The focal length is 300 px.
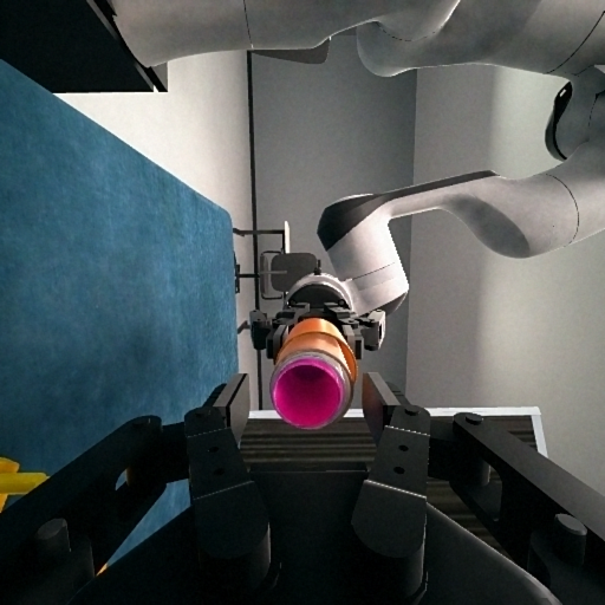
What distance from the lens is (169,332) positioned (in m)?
0.459

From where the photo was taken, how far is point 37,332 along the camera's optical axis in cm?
23.0

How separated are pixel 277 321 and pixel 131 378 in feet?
0.731

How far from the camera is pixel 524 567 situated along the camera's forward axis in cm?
7.4

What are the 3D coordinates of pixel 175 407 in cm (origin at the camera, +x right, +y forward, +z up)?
(-20.1, 47.5, -16.6)

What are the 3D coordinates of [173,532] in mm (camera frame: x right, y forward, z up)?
(-26, 60, -46)

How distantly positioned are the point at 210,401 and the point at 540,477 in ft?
0.359

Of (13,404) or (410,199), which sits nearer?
(13,404)

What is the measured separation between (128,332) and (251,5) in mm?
386

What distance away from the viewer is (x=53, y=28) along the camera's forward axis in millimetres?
322

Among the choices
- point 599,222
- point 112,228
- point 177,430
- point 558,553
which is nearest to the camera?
point 558,553

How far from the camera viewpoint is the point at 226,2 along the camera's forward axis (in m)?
0.322

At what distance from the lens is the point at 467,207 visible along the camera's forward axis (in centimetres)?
41.2

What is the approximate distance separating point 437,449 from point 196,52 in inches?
19.38

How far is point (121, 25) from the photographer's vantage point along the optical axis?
32.6 cm

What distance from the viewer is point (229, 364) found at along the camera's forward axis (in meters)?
0.833

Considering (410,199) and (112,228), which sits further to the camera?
(410,199)
